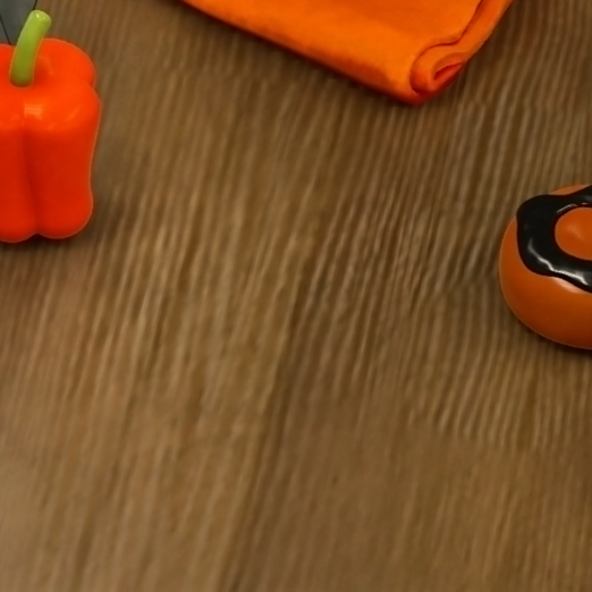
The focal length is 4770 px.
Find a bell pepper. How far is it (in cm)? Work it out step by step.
Pixel: (11, 140)
Opposite edges: (13, 46), (43, 235)
Span in pixels = sqrt((43 - 13)^2 + (235 - 46)^2) = 191 px
Real span: about 6.3 cm
Depth = focal length * real span / span in pixels = 4770 * 6.3 / 191 = 157.3 cm
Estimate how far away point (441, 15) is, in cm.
156.2
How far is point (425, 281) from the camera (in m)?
1.481
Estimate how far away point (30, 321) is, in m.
1.459
